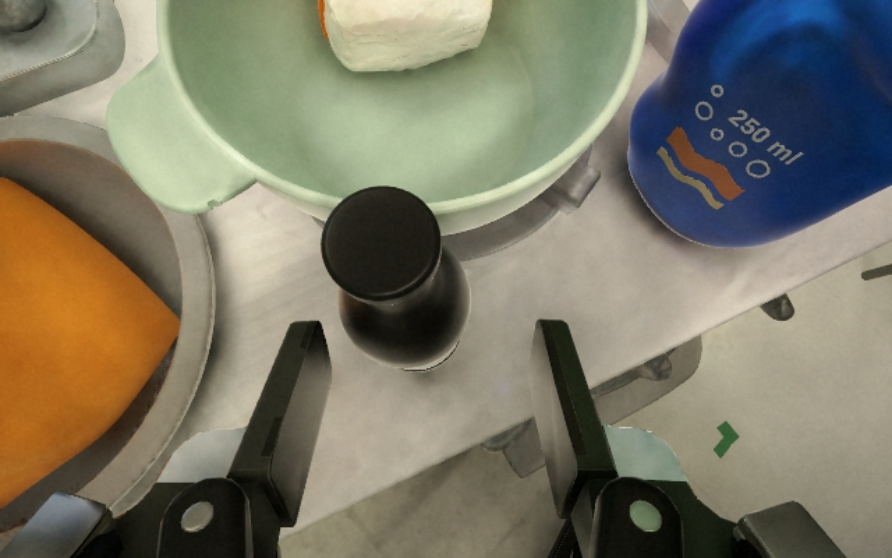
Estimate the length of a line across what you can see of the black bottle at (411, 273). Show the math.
Real size ~ 2.7 cm
Opposite edges: (337, 296), (459, 260)
Size in pixels = sqrt((459 - 337)**2 + (296 - 260)**2) = 127 px
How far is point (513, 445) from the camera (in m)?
0.38
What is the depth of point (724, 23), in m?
0.11
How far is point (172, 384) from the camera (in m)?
0.15
